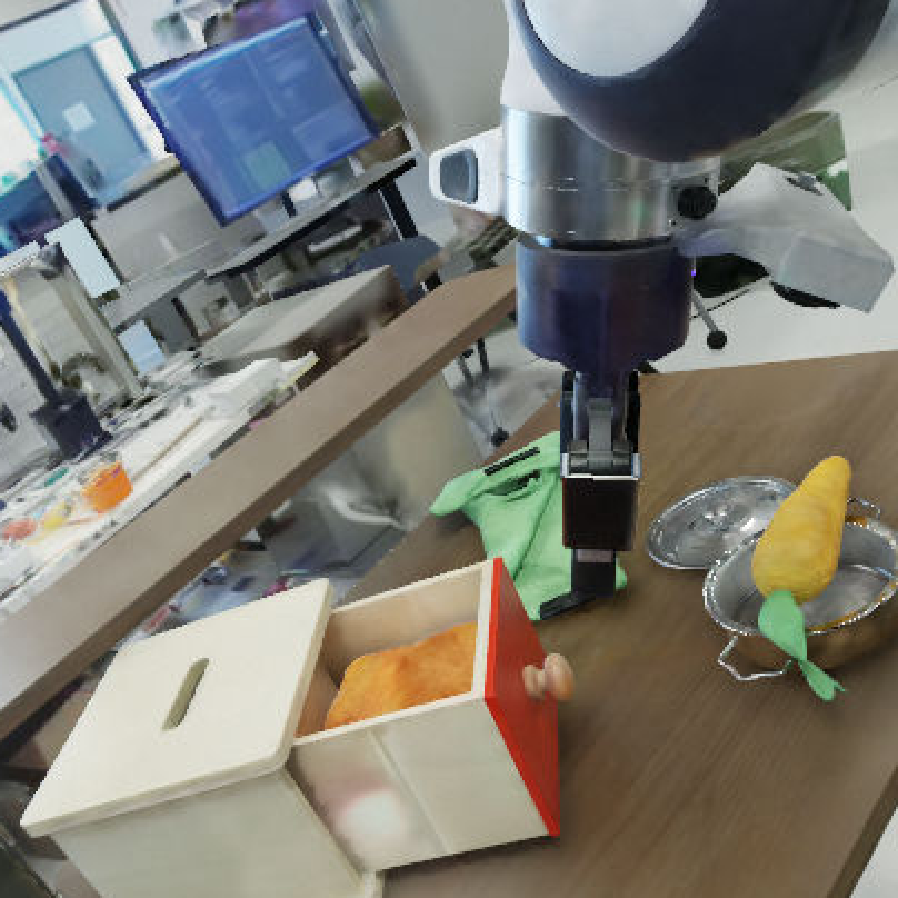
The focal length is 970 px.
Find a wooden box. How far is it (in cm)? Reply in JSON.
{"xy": [236, 774], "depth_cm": 43.9}
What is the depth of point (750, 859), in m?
0.41
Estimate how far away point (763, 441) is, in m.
0.68
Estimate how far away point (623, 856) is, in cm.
43.7
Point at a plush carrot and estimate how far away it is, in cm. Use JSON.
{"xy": [792, 543], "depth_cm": 47.1}
